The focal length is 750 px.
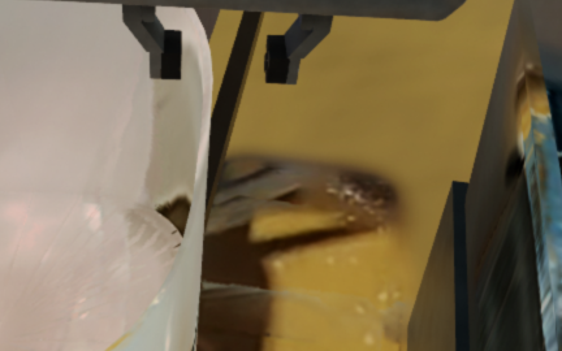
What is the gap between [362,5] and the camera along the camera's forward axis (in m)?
0.318

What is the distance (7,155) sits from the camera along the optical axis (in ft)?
1.775

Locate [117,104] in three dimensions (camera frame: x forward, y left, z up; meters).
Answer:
(0.503, 0.109, 0.047)

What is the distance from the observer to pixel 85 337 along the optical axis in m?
0.483

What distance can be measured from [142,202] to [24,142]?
94 millimetres

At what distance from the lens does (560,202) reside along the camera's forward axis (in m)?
0.513

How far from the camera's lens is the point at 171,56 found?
34.1cm

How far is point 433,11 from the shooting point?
32.3 centimetres

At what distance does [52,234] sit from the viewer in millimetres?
539

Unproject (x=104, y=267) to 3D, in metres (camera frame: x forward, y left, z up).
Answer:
(0.522, 0.123, -0.064)

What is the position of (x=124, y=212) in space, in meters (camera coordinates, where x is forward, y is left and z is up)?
(0.556, 0.116, -0.028)

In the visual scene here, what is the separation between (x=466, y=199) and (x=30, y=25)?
56.6 cm

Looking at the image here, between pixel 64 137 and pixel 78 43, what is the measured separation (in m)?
0.082

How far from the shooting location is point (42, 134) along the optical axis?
1.732 ft

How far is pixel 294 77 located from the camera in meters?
0.356
